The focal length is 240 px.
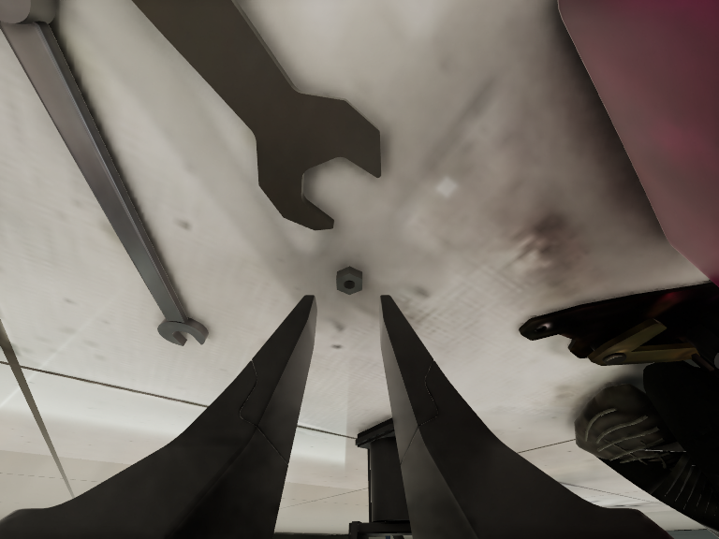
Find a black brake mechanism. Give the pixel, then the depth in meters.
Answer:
(601, 323), 0.131 meters

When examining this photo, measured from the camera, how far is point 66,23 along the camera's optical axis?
59mm

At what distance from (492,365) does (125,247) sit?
0.21m

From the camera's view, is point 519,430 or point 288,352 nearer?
point 288,352

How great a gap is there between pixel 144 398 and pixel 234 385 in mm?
219

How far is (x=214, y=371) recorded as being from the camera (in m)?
0.17

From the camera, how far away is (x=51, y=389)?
0.19m

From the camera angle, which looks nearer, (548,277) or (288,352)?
(288,352)

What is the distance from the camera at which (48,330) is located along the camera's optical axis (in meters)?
0.14

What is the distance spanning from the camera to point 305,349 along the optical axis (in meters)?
0.09

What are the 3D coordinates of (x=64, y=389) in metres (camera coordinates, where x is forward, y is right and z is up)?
(0.192, -0.236, -0.096)

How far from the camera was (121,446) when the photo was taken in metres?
0.30

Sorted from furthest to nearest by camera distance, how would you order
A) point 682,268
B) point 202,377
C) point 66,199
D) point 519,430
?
point 519,430 > point 202,377 > point 682,268 > point 66,199

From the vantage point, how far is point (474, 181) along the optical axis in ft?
0.28

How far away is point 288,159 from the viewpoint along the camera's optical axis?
74mm

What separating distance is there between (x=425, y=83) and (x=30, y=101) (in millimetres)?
113

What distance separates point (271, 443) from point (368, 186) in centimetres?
8.2

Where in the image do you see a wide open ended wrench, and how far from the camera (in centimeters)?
(315, 119), 6.8 centimeters

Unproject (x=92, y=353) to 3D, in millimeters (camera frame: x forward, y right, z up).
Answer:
(157, -174, -55)
